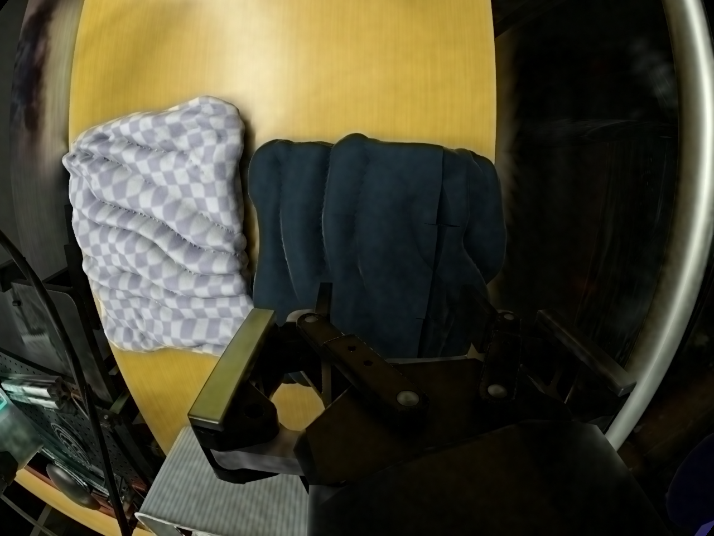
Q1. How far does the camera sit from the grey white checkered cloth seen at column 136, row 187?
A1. About 21 centimeters

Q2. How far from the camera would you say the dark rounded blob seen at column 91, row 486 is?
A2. About 39 centimeters

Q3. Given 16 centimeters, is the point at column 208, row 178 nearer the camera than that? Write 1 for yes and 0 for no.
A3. 0

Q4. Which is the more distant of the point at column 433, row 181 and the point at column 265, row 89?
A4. The point at column 265, row 89

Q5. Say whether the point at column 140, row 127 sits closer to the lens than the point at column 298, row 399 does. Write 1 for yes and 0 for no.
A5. 1

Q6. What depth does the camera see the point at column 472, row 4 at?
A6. About 20 centimeters

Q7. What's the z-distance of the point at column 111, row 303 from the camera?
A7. About 25 centimeters

